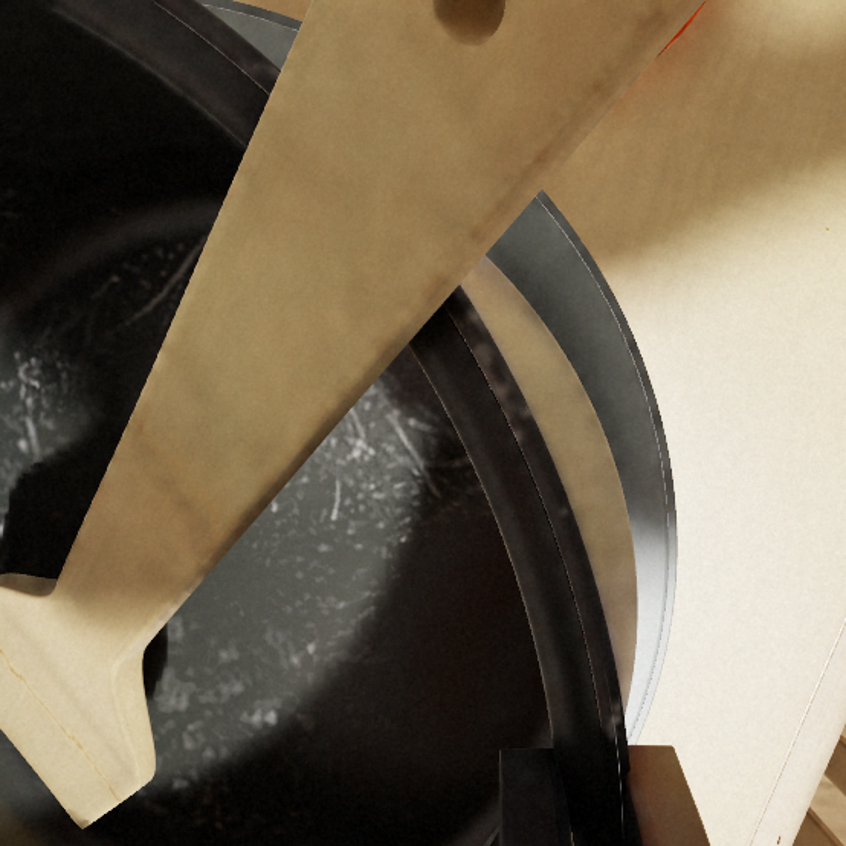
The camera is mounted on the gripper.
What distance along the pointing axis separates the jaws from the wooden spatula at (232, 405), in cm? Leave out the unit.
1.3
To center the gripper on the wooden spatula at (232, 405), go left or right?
left
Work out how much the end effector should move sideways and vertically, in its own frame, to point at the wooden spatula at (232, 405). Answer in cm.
left by 4.4 and up by 5.0
